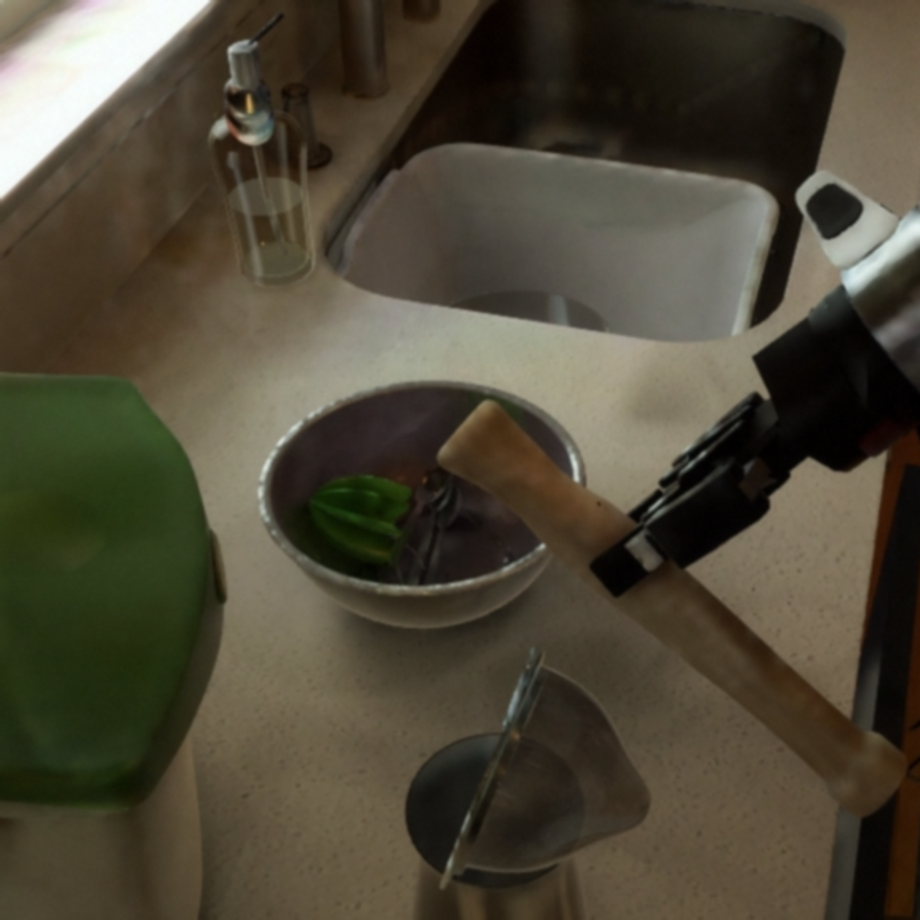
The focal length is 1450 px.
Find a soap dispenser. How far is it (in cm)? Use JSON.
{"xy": [277, 211], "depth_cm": 113.9}
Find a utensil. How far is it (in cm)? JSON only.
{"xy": [435, 484], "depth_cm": 98.1}
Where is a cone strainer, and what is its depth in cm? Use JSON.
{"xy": [550, 762], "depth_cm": 55.3}
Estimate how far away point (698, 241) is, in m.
1.434
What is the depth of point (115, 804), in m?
0.564
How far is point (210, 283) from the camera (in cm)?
118.3
